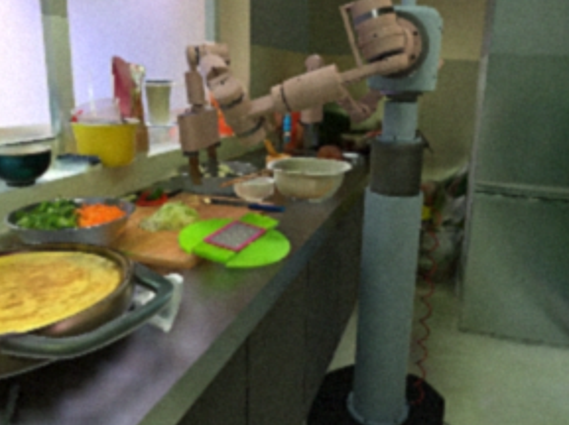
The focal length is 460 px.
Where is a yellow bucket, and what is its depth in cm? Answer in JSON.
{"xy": [117, 138], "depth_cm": 123.5}
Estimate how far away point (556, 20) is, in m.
1.775
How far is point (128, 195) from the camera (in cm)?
133.1
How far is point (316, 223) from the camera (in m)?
1.270
